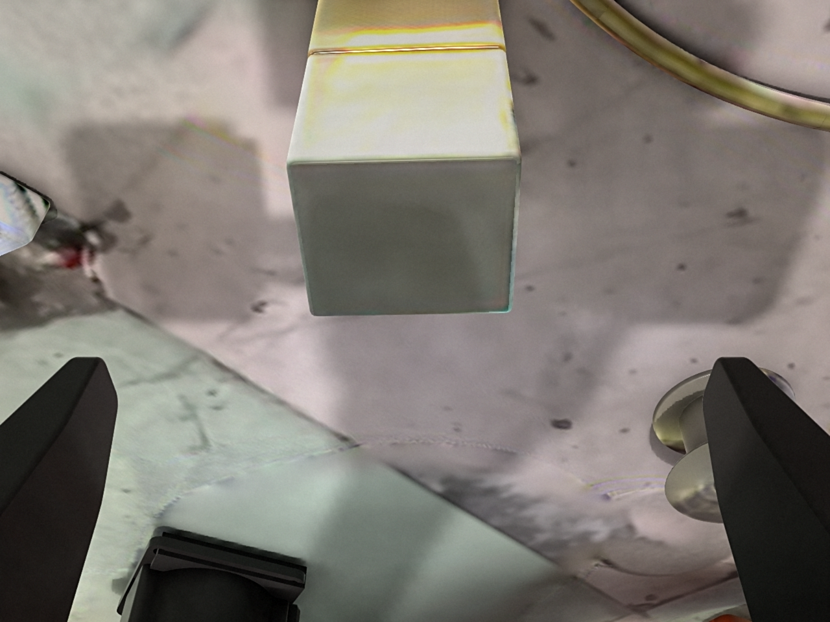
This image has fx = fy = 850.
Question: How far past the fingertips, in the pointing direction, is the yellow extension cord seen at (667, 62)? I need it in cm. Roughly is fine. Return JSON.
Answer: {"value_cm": 9}

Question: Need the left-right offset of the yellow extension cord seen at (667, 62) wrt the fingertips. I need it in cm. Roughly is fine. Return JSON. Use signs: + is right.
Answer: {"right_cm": 6}

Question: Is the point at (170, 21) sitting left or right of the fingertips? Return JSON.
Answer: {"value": "left"}

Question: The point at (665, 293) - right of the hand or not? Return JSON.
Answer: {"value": true}

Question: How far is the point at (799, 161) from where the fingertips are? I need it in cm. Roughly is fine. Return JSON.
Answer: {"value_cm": 15}

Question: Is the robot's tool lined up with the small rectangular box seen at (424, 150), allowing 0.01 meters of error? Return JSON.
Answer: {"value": false}

